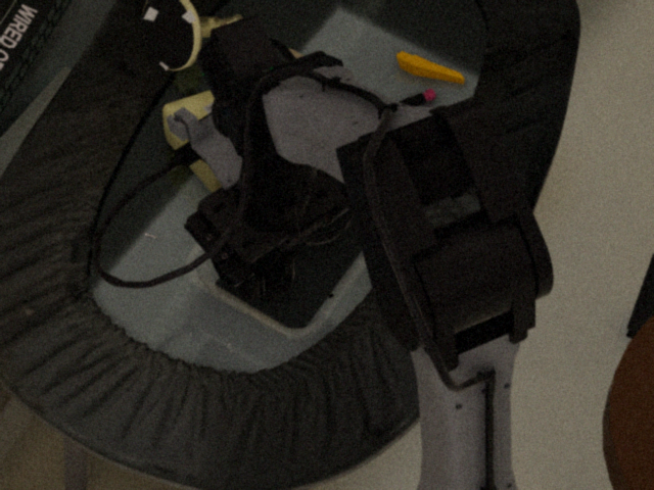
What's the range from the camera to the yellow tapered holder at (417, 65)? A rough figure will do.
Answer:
Close to 1.5 metres.
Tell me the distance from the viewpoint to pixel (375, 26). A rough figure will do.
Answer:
Close to 1.6 metres.
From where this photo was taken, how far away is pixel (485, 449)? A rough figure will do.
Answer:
Looks like 1.0 metres.
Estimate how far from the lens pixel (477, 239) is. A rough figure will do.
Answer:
Around 0.9 metres.
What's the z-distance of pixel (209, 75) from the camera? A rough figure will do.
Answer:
Approximately 1.2 metres.
